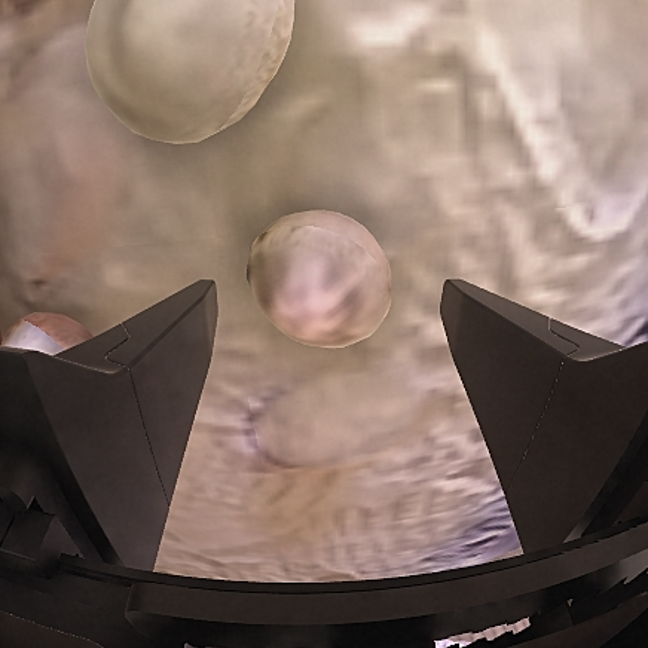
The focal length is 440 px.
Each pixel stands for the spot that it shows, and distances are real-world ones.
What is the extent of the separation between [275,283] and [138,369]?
48 mm

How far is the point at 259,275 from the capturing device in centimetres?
11.0

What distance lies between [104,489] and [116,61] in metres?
0.078

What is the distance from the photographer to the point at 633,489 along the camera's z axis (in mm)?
54

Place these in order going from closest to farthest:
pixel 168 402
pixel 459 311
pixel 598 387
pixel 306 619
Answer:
pixel 306 619 → pixel 598 387 → pixel 168 402 → pixel 459 311

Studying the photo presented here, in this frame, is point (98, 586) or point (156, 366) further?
point (156, 366)

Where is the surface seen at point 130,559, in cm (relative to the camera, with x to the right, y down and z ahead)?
(-3.1, 4.2, 6.4)

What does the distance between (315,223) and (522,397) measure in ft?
0.201

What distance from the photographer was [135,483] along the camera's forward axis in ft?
0.218

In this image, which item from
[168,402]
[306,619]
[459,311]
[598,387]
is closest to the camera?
[306,619]

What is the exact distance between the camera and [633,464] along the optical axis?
0.179ft

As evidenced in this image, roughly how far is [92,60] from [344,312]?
8.4 centimetres

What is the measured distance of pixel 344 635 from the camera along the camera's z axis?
3.3cm

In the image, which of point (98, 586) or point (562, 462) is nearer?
point (98, 586)

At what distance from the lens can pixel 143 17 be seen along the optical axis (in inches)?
2.45

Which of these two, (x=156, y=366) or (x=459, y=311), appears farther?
(x=459, y=311)

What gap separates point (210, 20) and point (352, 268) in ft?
0.209

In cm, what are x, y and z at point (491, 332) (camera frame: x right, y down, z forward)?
(3.6, 0.3, 9.0)

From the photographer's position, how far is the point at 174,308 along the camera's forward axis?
0.286 ft

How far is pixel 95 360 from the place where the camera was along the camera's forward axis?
2.47 inches

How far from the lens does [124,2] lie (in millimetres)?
62

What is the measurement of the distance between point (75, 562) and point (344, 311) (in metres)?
0.081

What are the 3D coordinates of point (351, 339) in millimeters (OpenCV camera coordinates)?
(7, 4, 120)
